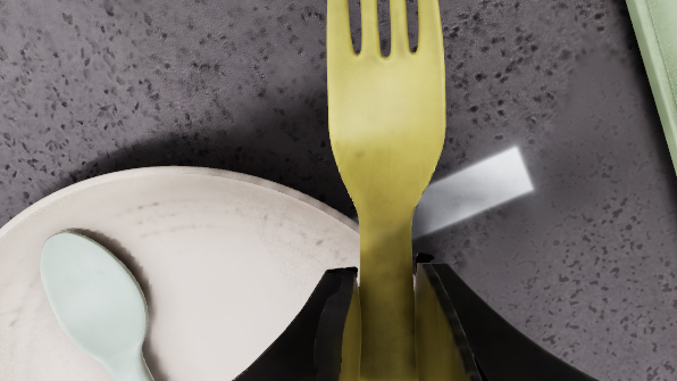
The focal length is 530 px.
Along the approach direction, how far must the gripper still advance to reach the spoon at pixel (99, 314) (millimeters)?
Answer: About 61 millimeters.
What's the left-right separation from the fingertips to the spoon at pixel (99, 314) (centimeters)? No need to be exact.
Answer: I'd say 11 centimeters left.
